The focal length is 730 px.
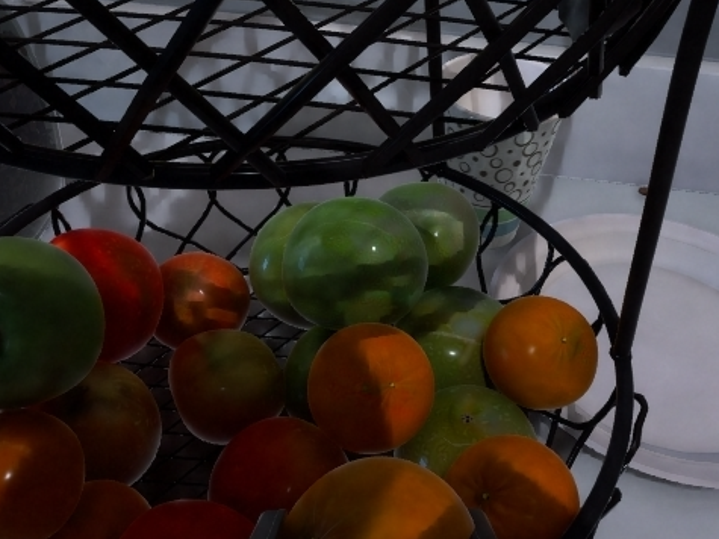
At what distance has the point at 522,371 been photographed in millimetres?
316

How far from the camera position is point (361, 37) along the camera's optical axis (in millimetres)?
106

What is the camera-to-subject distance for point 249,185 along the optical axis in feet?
0.440

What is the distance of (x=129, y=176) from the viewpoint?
133 mm

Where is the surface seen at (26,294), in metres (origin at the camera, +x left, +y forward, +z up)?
(0.125, 0.276, -0.009)

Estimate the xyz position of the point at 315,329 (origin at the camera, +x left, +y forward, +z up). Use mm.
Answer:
(22, 367, -30)

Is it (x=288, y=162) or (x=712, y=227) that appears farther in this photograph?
(x=712, y=227)

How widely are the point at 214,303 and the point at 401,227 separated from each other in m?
0.116

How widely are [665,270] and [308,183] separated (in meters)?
0.441

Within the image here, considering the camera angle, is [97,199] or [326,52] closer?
[326,52]

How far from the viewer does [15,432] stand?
0.921 feet

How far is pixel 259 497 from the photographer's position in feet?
0.977

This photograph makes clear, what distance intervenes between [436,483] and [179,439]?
0.859 feet

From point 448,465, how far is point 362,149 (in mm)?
196

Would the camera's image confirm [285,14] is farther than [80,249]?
No

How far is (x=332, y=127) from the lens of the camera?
592mm

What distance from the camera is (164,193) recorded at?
557 millimetres
